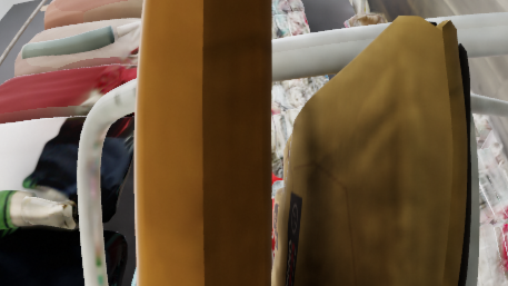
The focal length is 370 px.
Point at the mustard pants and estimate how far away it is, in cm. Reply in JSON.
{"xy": [189, 105], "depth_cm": 5.2}
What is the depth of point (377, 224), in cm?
10.6
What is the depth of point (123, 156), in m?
1.006
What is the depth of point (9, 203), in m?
0.815
